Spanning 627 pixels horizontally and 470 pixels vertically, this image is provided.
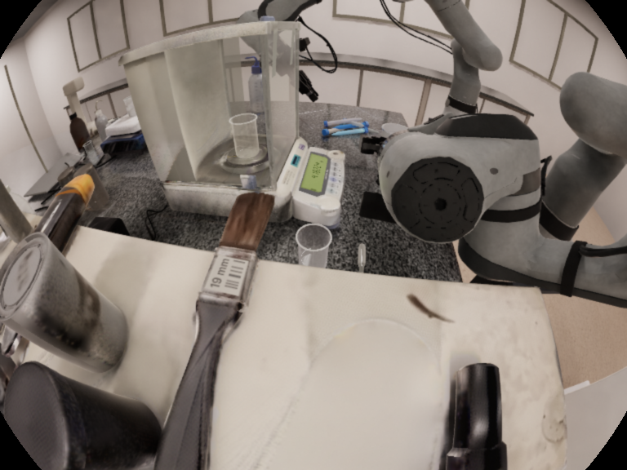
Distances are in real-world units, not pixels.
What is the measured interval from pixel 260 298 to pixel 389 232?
39.0cm

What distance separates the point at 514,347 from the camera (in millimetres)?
88

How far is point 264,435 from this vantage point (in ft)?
0.226

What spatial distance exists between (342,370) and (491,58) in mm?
873

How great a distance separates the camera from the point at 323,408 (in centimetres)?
7.7

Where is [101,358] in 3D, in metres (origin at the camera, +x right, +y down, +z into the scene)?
(-0.090, 0.052, 0.068)

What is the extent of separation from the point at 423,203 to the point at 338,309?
10.6 cm

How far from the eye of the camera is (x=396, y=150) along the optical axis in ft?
0.642

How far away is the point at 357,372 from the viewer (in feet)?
0.285

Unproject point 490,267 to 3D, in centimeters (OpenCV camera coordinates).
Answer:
(18.1, 3.3, 20.8)

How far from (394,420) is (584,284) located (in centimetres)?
21.1

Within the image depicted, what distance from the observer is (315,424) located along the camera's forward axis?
73 millimetres

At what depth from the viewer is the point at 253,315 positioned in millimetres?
102

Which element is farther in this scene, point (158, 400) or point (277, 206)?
point (277, 206)

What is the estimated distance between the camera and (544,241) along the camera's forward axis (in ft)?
0.593

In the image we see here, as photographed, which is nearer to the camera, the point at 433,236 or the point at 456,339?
the point at 456,339
